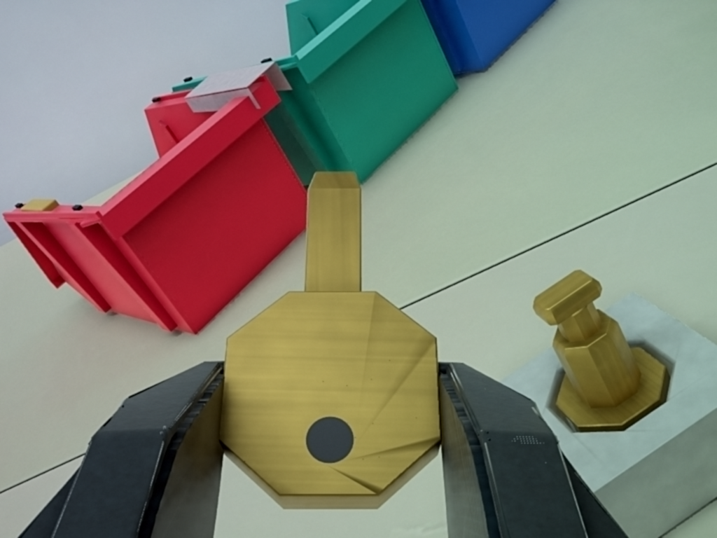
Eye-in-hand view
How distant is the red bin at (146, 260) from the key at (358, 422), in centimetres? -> 29.2 cm
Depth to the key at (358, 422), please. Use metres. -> 0.105 m
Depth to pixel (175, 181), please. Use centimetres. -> 37.1 cm
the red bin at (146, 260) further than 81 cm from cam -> No
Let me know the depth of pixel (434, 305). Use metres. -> 0.319 m
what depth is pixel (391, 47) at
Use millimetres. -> 450 mm
